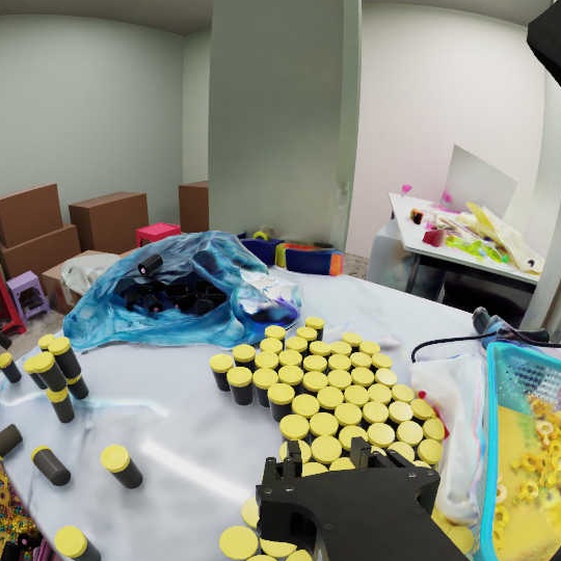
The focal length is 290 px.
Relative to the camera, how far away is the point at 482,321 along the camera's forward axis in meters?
0.515

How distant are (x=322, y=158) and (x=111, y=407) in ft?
2.362

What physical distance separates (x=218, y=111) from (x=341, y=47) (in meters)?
0.388

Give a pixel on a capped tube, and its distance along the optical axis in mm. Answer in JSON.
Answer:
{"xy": [83, 554], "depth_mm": 125}

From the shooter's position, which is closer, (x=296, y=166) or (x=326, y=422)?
(x=326, y=422)

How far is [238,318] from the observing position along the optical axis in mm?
478

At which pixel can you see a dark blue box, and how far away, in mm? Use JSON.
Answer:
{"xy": [316, 260], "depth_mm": 747}

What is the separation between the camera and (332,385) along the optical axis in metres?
0.345

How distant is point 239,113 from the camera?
724 mm

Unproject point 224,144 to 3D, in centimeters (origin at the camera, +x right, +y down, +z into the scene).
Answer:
(-15.6, -39.5, 77.4)

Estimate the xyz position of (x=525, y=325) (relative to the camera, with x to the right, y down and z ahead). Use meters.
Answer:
(0.937, 0.153, 0.831)

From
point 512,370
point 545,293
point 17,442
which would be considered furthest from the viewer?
point 545,293

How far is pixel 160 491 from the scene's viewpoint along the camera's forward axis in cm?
23.6

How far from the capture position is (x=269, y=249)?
781 millimetres

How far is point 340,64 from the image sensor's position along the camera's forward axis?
599mm

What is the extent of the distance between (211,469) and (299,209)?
675 millimetres

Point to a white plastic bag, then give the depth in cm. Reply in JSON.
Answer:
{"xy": [452, 395], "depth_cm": 29.2}

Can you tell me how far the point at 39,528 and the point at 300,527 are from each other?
308 millimetres

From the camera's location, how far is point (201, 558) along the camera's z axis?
0.176m

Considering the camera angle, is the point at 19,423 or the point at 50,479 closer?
the point at 50,479
